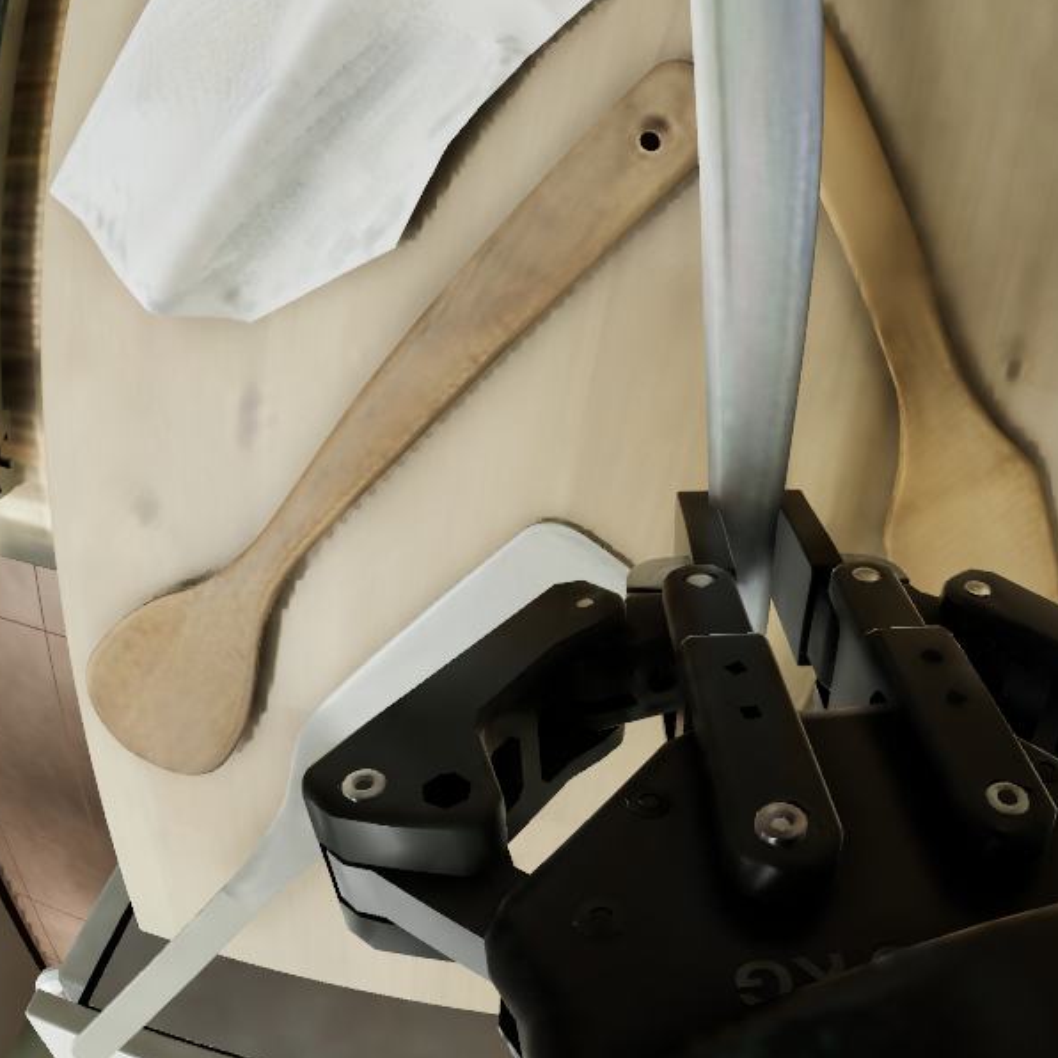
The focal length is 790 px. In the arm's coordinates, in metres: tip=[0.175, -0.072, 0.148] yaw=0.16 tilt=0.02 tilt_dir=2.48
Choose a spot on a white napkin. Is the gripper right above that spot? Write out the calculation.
White napkin: pixel (279, 171)
Going straight down, the gripper lands at: (698, 432)
Error right in the picture: about -0.116 m
Error up in the picture: about 0.083 m
Picture right, in the arm's axes = (cos(yaw), sin(yaw)) = (cos(0.16), sin(0.16)) = (0.987, 0.159)
Picture up, in the arm's axes = (-sin(yaw), cos(yaw)) = (-0.159, 0.987)
Move = error right * picture right + error up * picture up = -0.116 * (0.987, 0.159) + 0.083 * (-0.159, 0.987) = (-0.128, 0.063) m
Goal = tip + move = (0.175, -0.072) + (-0.128, 0.063) = (0.047, -0.009) m
Length of the move = sqrt((-0.128)^2 + 0.063^2) = 0.143 m
Lined up (within 0.02 m)? 0.143 >= 0.02, so no
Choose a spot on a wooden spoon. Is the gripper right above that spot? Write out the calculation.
Wooden spoon: pixel (178, 657)
Going straight down, the gripper lands at: (698, 432)
Error right in the picture: about -0.190 m
Error up in the picture: about -0.083 m
Picture right, in the arm's axes = (cos(yaw), sin(yaw)) = (cos(0.16), sin(0.16)) = (0.987, 0.159)
Picture up, in the arm's axes = (-sin(yaw), cos(yaw)) = (-0.159, 0.987)
Move = error right * picture right + error up * picture up = -0.190 * (0.987, 0.159) + (-0.083) * (-0.159, 0.987) = (-0.174, -0.112) m
Goal = tip + move = (0.175, -0.072) + (-0.174, -0.112) = (0.001, -0.184) m
Length of the move = sqrt((-0.174)^2 + (-0.112)^2) = 0.207 m
Lined up (within 0.02 m)? 0.207 >= 0.02, so no
